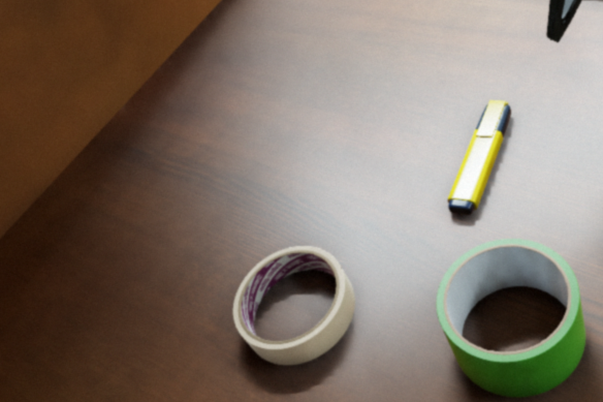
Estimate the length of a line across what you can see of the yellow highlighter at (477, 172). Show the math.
Real span ≈ 2.5 cm
Edge pixels: (460, 166), (488, 176)
Span in pixels = √((488 − 460)² + (176 − 166)²) = 30 px
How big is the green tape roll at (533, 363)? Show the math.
Real span ≈ 10.1 cm
Edge pixels: (482, 244), (548, 390)
Span in pixels = √((548 − 482)² + (390 − 244)²) = 160 px
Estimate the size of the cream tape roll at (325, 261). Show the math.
Real span ≈ 8.7 cm
Edge pixels: (250, 345), (339, 265)
Span in pixels = √((339 − 250)² + (345 − 265)²) = 120 px
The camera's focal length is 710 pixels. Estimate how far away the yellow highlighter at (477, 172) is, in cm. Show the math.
Depth = focal length × real span ÷ span in pixels = 710 × 2.5 ÷ 30 = 59.2 cm
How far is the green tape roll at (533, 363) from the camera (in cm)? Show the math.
Depth = focal length × real span ÷ span in pixels = 710 × 10.1 ÷ 160 = 44.8 cm
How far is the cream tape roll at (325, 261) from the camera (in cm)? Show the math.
Depth = focal length × real span ÷ span in pixels = 710 × 8.7 ÷ 120 = 51.5 cm
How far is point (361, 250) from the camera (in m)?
0.569
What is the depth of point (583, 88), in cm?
60.9
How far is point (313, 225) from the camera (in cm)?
60.2
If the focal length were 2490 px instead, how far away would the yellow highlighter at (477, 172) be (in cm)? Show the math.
Depth = focal length × real span ÷ span in pixels = 2490 × 2.5 ÷ 30 = 207.5 cm
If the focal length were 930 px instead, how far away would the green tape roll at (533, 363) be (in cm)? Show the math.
Depth = focal length × real span ÷ span in pixels = 930 × 10.1 ÷ 160 = 58.7 cm
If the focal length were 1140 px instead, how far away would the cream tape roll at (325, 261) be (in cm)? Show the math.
Depth = focal length × real span ÷ span in pixels = 1140 × 8.7 ÷ 120 = 82.7 cm
